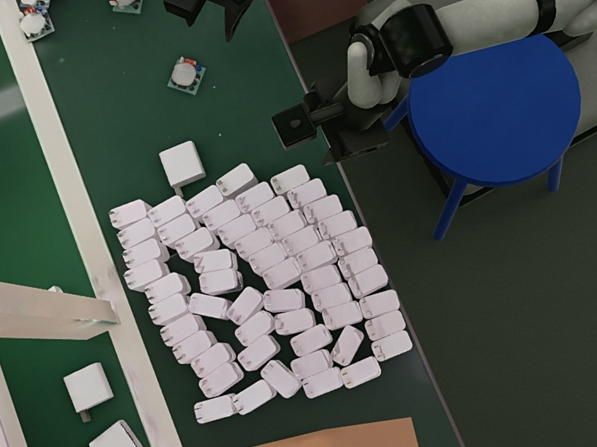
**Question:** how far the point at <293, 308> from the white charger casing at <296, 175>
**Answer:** 18.1 cm

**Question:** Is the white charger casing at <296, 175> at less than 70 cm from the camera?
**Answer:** nope

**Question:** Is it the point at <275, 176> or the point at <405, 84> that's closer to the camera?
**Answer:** the point at <275, 176>

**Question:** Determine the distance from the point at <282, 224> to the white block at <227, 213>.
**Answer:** 7.8 cm

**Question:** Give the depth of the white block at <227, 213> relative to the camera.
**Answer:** 114.8 cm

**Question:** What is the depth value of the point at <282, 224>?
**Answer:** 113.8 cm

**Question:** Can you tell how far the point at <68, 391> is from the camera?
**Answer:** 116.3 cm

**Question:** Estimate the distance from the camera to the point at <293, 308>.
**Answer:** 111.9 cm

